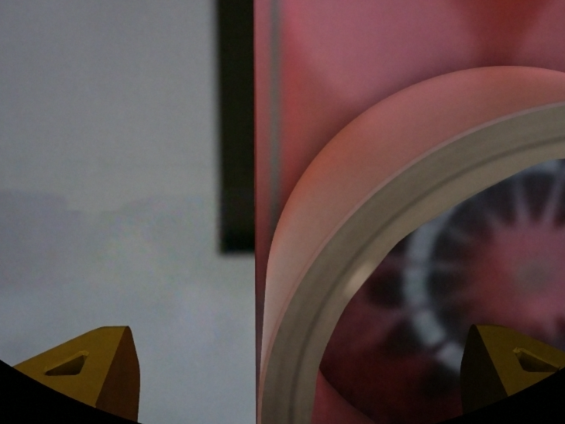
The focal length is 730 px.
real distance the spot at [467, 252] to the spot at [454, 361] (inches) = 1
camera-to-spot at [454, 361] distance (inches) = 6
depth to the spot at [467, 252] (inches) = 6
distance the spot at [376, 12] to the spot at [535, 222] (inches) = 2
the spot at [376, 12] depth value (inches) = 5
camera range to the spot at [555, 274] (inches) = 6
depth at the spot at [432, 225] (inches) = 6
the spot at [332, 359] camera range (inches) = 6
